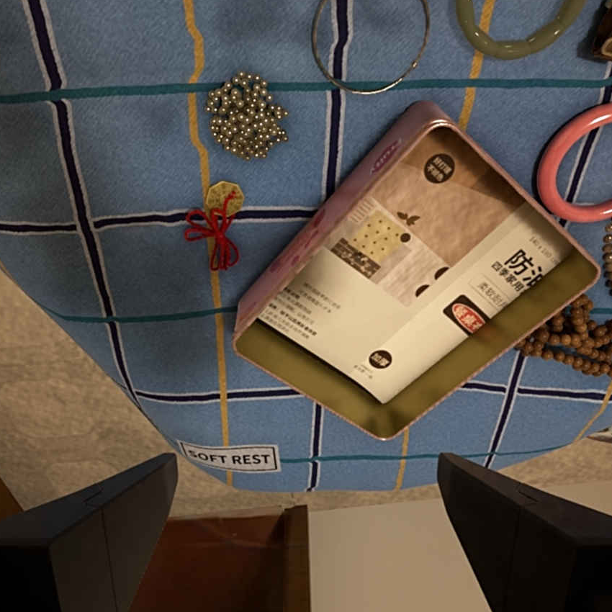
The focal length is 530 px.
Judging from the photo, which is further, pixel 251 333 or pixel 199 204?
pixel 251 333

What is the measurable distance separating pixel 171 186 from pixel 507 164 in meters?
0.218

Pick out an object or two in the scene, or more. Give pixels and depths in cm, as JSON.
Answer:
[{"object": "pink tin box", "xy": [546, 302], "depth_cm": 36.4}, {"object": "pink bangle", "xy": [547, 173], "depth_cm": 34.2}, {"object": "brown wooden bead string", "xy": [579, 323], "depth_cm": 38.8}, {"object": "red cord coin pendant", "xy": [225, 201], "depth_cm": 34.7}, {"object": "bead chain", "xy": [261, 114], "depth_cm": 30.7}]

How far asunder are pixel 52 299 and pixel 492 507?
1.146ft

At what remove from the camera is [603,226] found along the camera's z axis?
0.371 meters

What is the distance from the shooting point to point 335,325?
0.412m

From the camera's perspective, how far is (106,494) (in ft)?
0.425

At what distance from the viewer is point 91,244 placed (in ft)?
1.182

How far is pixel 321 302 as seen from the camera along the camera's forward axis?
15.74 inches

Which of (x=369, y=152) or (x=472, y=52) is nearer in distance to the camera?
(x=472, y=52)

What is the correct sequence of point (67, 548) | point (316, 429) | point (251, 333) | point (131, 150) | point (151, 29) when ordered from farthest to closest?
point (316, 429) → point (251, 333) → point (131, 150) → point (151, 29) → point (67, 548)

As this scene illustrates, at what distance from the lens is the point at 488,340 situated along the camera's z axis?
389 millimetres

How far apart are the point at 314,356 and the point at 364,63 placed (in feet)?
0.714

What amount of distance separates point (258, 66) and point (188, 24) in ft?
0.139

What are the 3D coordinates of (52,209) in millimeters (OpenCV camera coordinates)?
(-163, -62, 344)

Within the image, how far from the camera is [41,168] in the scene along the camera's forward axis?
329 mm

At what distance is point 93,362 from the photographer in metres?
1.265

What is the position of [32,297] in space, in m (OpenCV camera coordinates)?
(-0.213, -0.007, 0.414)
